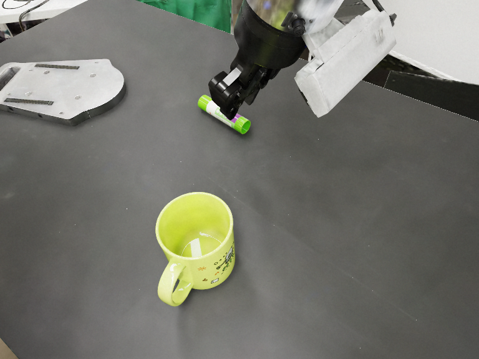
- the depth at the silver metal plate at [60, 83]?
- The silver metal plate at [60, 83] appears at a camera distance of 65.1 cm.
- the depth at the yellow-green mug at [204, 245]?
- The yellow-green mug at [204, 245] appears at a camera distance of 44.3 cm.
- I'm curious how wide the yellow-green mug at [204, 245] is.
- The yellow-green mug at [204, 245] measures 8.4 cm across.
